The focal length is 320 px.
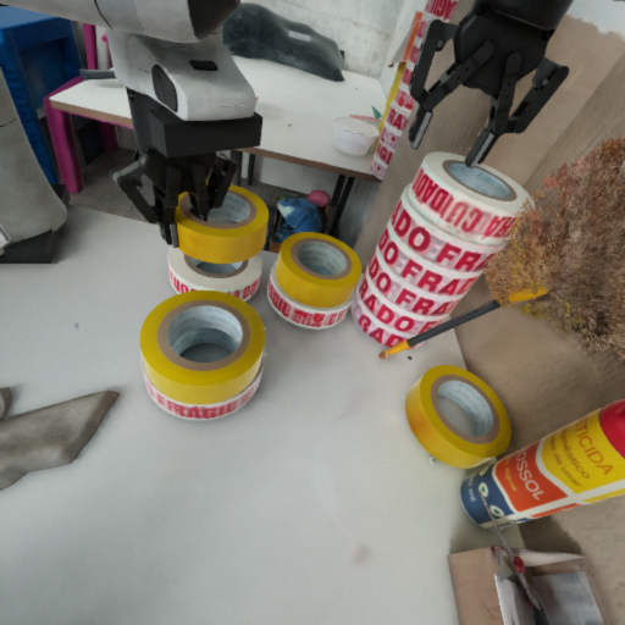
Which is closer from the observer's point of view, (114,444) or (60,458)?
(60,458)

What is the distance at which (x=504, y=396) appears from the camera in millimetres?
448

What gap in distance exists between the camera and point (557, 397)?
37.0 centimetres

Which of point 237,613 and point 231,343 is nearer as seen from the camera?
point 237,613

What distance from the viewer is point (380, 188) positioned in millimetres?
863

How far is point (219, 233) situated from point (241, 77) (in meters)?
0.166

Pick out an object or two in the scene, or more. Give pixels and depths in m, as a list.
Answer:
- grey cleaning cloth (45, 442): 0.305 m
- yellow tape roll (221, 374): 0.324 m
- brown duster (576, 231): 0.286 m

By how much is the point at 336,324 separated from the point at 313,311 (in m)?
0.063

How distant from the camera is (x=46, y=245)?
44.7cm

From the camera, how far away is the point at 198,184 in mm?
358

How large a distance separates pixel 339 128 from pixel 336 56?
990 mm

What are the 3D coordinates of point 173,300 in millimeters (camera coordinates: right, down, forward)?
(-159, -13, 369)

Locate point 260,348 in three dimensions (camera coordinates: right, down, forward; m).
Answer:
(-0.057, 0.040, 0.356)

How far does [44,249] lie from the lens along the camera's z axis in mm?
440

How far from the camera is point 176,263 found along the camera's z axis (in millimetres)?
466

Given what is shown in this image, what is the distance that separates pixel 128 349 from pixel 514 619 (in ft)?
1.485

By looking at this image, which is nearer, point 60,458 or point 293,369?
point 60,458

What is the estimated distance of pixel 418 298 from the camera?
43.5 centimetres
